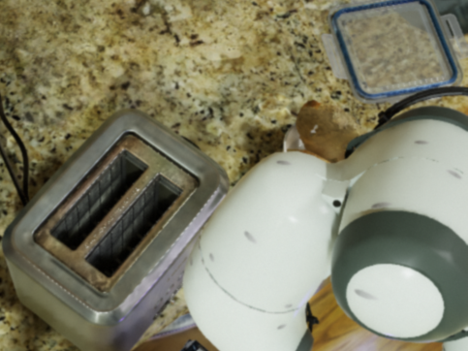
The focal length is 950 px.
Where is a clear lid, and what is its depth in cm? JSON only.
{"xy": [421, 45], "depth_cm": 149.5}
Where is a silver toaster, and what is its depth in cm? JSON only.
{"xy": [137, 199], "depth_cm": 117.1}
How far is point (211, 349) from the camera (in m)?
1.866
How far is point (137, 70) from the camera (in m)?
1.464
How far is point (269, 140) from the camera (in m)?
1.419
